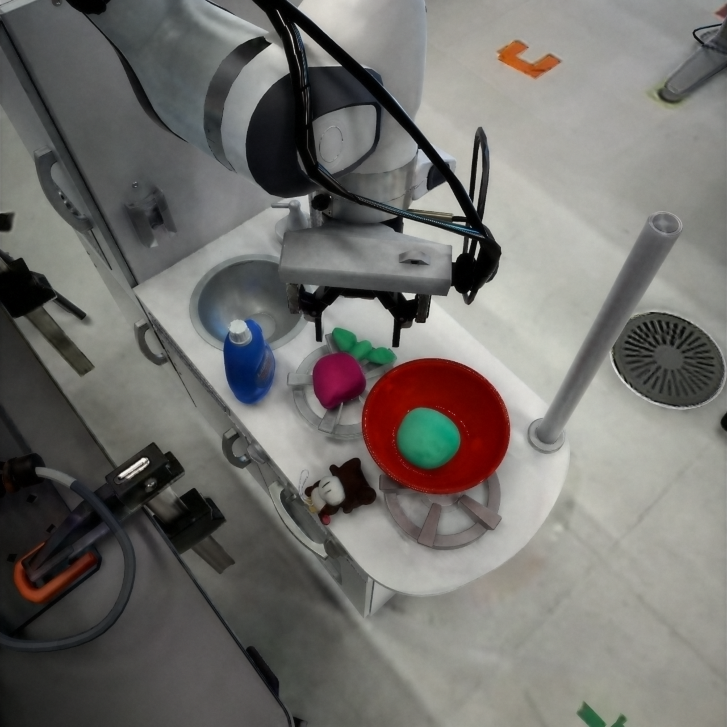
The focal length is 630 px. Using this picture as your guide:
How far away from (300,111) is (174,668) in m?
0.33

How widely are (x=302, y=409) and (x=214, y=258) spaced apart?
27.5cm

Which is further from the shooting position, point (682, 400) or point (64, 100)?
point (682, 400)

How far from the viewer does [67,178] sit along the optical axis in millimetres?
718

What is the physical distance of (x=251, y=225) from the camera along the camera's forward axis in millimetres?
918

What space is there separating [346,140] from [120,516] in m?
0.28

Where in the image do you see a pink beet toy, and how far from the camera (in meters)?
[334, 371], 0.733 meters

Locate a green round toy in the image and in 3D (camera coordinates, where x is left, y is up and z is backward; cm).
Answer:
[422,437], at (-6.2, -7.7, -66.3)

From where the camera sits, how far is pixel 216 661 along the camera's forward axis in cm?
35.0

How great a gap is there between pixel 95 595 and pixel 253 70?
1.079 feet

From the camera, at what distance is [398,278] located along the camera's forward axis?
1.605 ft

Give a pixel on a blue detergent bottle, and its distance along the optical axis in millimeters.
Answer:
[250,375], 719 millimeters

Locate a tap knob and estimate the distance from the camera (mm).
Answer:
[295, 213], 858 mm

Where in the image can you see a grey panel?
[15,101]

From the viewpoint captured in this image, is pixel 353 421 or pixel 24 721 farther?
pixel 353 421

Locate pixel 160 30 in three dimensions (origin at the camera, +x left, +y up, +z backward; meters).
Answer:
(0.137, 0.224, -0.426)

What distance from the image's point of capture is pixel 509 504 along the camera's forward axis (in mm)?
715

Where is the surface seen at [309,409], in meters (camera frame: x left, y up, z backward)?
(0.064, -0.055, -0.759)

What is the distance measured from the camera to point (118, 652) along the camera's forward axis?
353mm

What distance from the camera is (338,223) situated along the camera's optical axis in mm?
525

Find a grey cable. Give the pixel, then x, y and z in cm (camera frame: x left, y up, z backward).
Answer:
[65,643], at (15.2, -14.3, -32.3)

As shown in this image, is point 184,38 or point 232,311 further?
point 232,311

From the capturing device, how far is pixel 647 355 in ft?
4.32
